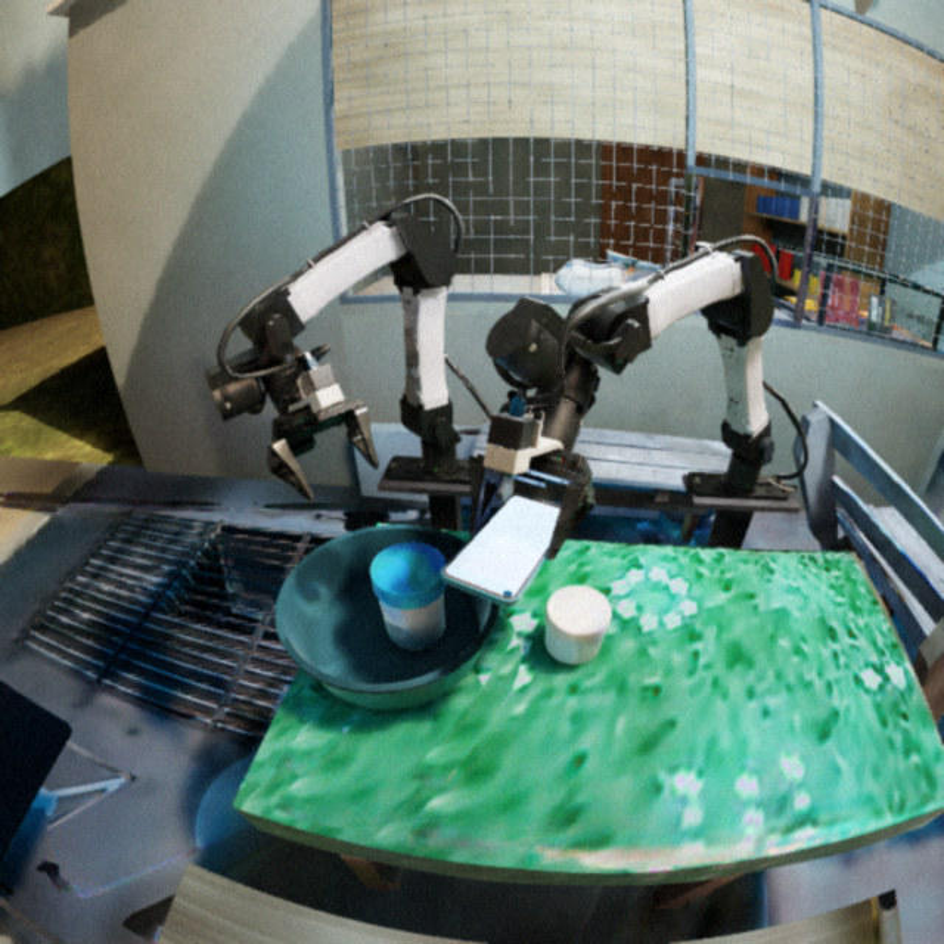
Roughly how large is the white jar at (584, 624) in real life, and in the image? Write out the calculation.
True span ≈ 7.1 cm
Edge pixels: (545, 624), (609, 624)
Apparent span = 609 - 545 = 64 px
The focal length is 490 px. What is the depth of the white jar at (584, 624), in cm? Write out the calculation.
Depth = focal length · true span / apparent span = 490 · 7.1 / 64 = 54.4 cm
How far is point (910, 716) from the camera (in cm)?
38.6
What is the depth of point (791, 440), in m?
1.524
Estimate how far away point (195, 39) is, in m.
0.997
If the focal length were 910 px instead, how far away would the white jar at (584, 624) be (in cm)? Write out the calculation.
Depth = focal length · true span / apparent span = 910 · 7.1 / 64 = 101.0 cm
